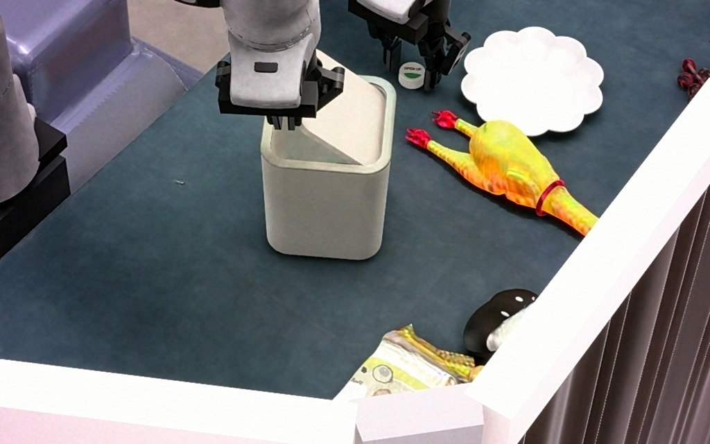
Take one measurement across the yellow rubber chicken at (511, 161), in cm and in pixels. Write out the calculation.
Physical span ≈ 7.5 cm
Opposite edges: (490, 192), (528, 138)
Span in the image = √((528 − 490)² + (192 − 138)²) = 66 px
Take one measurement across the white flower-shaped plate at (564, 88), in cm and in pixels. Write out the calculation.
Physical span ≈ 17.1 cm
Opposite edges: (466, 58), (601, 104)
Span in the image = √((601 − 466)² + (104 − 58)²) = 143 px
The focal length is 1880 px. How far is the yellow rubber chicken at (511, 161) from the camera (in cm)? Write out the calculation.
Distance = focal length × physical span ÷ span in the image = 1880 × 7.5 ÷ 66 = 213.6 cm
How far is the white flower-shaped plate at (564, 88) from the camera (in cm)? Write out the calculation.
Distance = focal length × physical span ÷ span in the image = 1880 × 17.1 ÷ 143 = 224.8 cm
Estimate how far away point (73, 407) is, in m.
0.742
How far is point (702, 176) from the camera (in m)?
0.841
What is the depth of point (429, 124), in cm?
220.5
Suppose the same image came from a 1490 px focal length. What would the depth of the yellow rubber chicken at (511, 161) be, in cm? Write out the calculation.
Distance = focal length × physical span ÷ span in the image = 1490 × 7.5 ÷ 66 = 169.3 cm
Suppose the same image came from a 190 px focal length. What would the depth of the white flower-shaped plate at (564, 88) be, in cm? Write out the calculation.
Distance = focal length × physical span ÷ span in the image = 190 × 17.1 ÷ 143 = 22.7 cm
